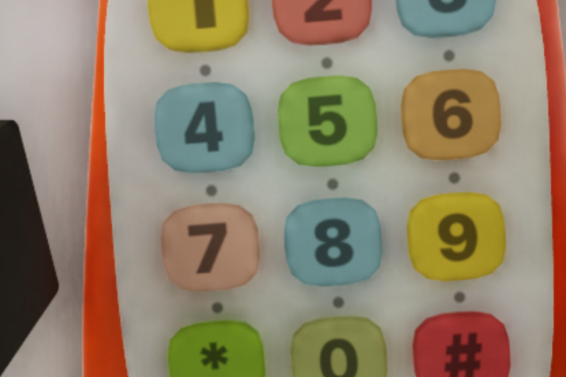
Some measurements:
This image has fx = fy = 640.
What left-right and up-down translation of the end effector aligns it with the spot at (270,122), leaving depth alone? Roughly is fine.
The in-plane displacement between the gripper axis and the spot at (270,122) amounts to 1 cm to the left and 1 cm up.
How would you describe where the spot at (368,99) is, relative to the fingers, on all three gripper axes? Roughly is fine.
I can touch the spot at (368,99) with my fingertips by moving 0 cm to the right, 1 cm up and 1 cm forward.
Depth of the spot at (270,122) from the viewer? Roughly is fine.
The range from the camera to the spot at (270,122) is 8 cm.
